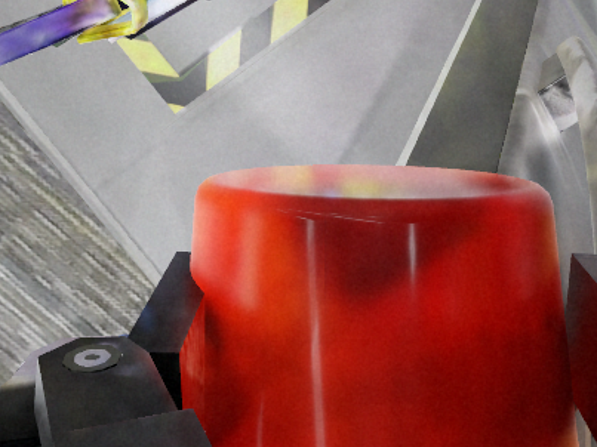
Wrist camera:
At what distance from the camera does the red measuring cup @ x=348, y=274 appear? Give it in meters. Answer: Roughly 0.109 meters.
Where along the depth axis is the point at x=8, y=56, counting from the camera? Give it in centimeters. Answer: 45.5 centimeters from the camera.
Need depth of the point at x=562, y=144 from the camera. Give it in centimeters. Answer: Around 54.0 centimeters.
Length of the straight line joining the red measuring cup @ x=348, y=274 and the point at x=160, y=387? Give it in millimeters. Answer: I'd say 30 millimeters.
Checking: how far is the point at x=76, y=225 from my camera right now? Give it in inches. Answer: Estimated at 66.0 inches.
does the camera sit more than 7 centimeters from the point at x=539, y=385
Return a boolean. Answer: true
